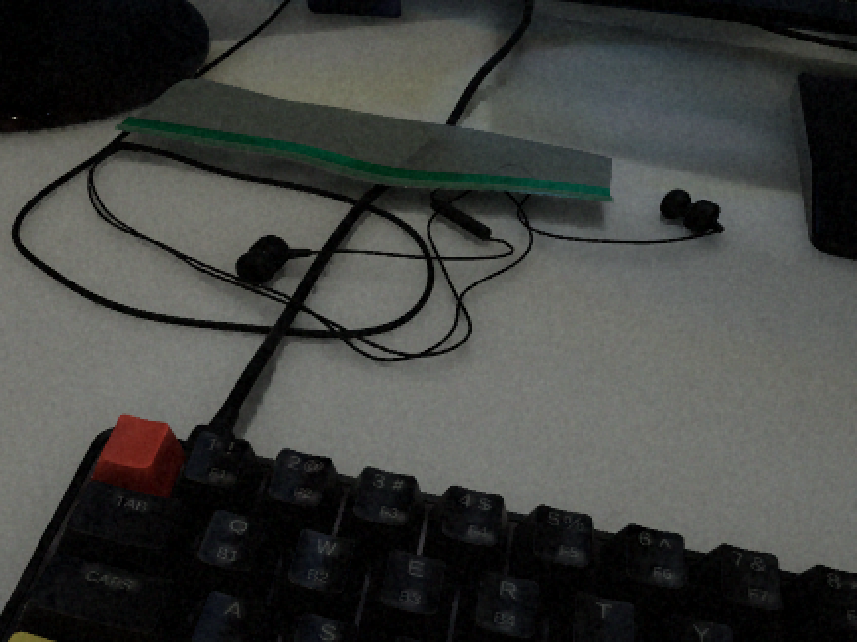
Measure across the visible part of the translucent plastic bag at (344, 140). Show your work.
Physical size ~ 19.5 cm
Edges: (150, 104), (609, 191)
Apparent size = sqrt((609 - 150)**2 + (191 - 104)**2) = 467 px
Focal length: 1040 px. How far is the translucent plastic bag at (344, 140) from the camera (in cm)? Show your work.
Distance = focal length * physical size / apparent size = 1040 * 19.5 / 467 = 43.4 cm
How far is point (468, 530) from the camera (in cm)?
22.0
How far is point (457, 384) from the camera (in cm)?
32.1
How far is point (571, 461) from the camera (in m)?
0.296
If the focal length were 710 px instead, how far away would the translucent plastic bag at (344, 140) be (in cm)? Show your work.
Distance = focal length * physical size / apparent size = 710 * 19.5 / 467 = 29.6 cm
